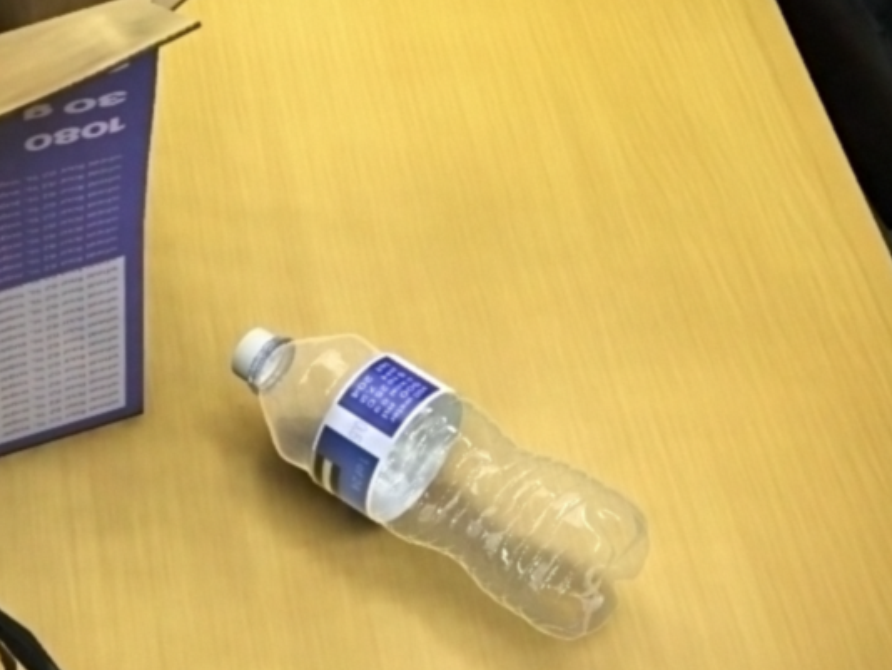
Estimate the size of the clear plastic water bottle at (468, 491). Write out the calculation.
Actual size: about 18.8 cm
Endpoints: (254, 358), (616, 583)
Apparent size = sqrt((616 - 254)^2 + (583 - 358)^2) = 426 px
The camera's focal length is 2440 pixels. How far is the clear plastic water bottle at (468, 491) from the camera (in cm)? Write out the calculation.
Depth = focal length * actual size / apparent size = 2440 * 18.8 / 426 = 107.7 cm
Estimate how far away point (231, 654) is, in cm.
102.4
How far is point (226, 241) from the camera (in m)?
1.200
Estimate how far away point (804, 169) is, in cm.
125.8
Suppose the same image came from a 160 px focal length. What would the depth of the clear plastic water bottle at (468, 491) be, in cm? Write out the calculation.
Depth = focal length * actual size / apparent size = 160 * 18.8 / 426 = 7.1 cm
